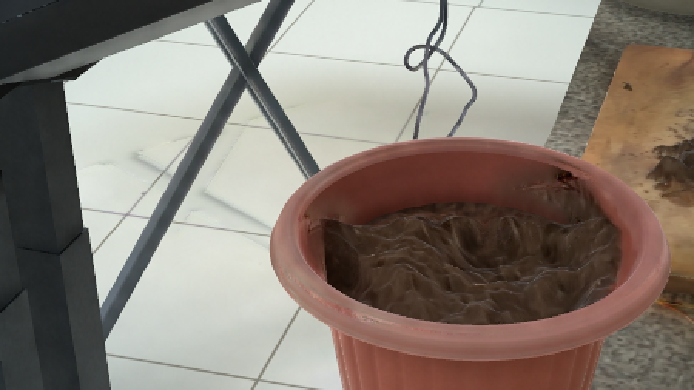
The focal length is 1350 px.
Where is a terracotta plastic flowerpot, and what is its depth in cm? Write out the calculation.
Location: (415, 373)
Edges: (283, 288), (662, 288)
Apparent size = 662 - 283 = 379 px
Physical size ≈ 15.2 cm
Distance = focal length * physical size / apparent size = 1350 * 15.2 / 379 = 54.1 cm
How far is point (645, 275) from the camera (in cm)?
54.3
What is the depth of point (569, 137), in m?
0.935
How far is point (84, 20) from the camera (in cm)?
60.6
